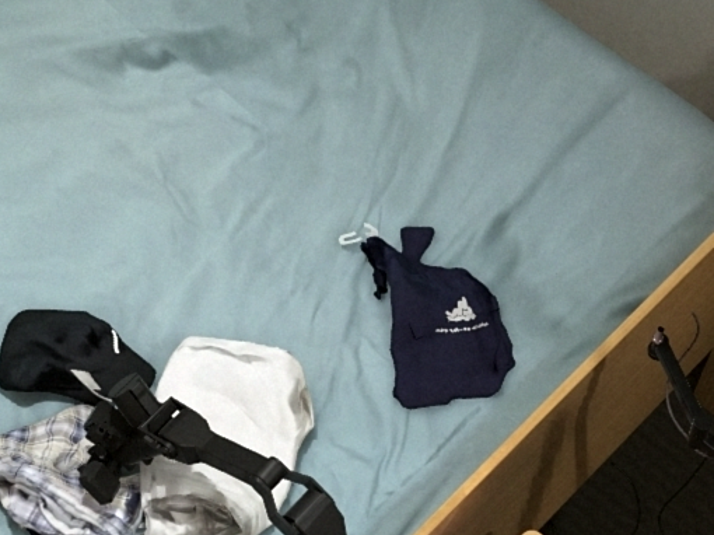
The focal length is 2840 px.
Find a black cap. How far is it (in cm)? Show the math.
Position in the image: (34, 356)
Edges: (1, 343), (155, 369)
Span in pixels = sqrt((155 - 1)^2 + (369 - 343)^2) = 156 px
Real span: about 25.3 cm
Depth = focal length * real span / span in pixels = 2840 * 25.3 / 156 = 460.6 cm
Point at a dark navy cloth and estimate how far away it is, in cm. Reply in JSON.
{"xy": [431, 313], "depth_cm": 463.2}
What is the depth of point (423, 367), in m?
4.602
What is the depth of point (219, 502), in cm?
439.3
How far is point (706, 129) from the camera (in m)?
4.924
